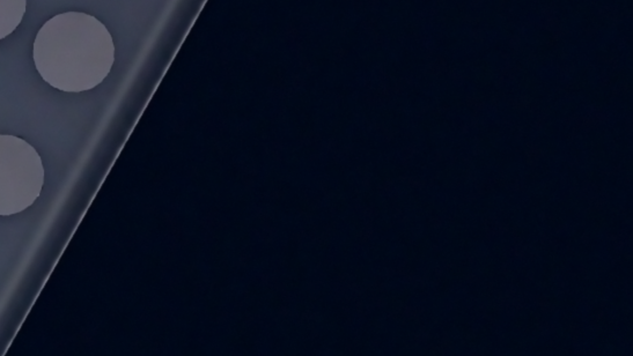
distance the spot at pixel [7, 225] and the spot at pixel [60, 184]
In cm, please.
0.7 centimeters.
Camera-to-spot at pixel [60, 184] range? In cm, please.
27.5 centimeters.
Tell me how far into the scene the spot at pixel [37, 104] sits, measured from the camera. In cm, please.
27.5 centimeters.
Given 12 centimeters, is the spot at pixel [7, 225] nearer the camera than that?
No.
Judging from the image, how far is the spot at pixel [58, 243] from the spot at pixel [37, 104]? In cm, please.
1.4 centimeters.
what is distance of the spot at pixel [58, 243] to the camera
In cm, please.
27.6 centimeters.
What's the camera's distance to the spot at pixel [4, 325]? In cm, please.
27.5 centimeters.
